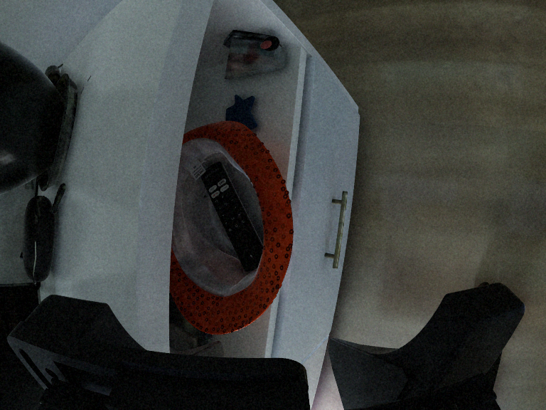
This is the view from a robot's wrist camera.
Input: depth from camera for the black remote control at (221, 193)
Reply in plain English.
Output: From the lens, the black remote control at (221, 193) is about 36.6 cm away.
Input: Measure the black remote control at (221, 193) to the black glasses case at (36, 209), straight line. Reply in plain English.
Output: In the real scene, the black remote control at (221, 193) and the black glasses case at (36, 209) are separated by 26.3 cm, point to point.
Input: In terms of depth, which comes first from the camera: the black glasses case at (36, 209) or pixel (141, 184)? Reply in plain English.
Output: When the black glasses case at (36, 209) and pixel (141, 184) are compared by distance to the camera, the closer is pixel (141, 184).
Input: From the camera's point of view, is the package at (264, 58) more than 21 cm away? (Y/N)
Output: Y
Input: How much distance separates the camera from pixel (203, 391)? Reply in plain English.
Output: The camera is separated from pixel (203, 391) by 3.1 cm.
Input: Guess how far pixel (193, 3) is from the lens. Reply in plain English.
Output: The image puts pixel (193, 3) at a depth of 17.8 cm.
